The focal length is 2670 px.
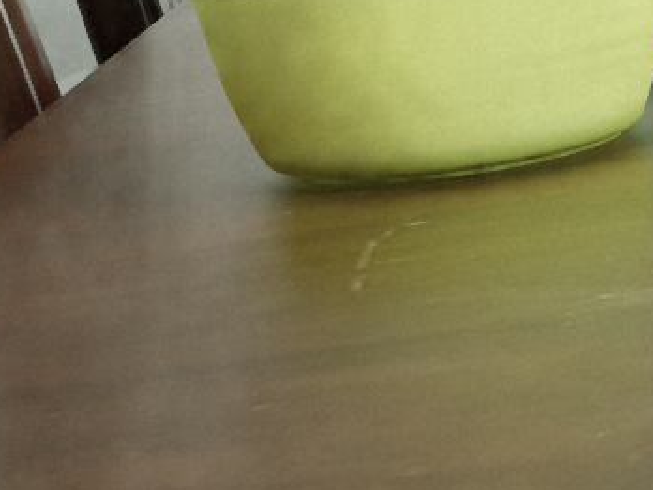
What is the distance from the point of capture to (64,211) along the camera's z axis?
2.146 feet

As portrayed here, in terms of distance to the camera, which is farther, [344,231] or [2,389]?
[344,231]

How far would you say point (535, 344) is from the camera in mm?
441

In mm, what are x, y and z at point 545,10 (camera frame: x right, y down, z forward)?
(49, -53, 601)

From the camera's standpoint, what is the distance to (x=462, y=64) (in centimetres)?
60.0

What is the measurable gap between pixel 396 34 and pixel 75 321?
0.122 m

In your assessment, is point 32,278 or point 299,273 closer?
point 299,273

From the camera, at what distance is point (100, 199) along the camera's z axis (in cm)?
66.4

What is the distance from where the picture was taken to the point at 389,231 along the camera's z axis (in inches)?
22.19

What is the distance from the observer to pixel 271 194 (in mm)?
635

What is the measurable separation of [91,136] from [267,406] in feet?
1.232

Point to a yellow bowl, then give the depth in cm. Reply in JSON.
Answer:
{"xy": [558, 57], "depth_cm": 60.6}

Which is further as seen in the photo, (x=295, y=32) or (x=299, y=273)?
(x=295, y=32)

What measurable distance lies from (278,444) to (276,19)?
22.4 centimetres

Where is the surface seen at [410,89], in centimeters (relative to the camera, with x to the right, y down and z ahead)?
(1.9, -3.5, 60.3)

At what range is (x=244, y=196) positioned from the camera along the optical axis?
25.12 inches

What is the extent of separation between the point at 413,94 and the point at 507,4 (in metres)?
0.029

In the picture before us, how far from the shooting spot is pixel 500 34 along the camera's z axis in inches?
23.58
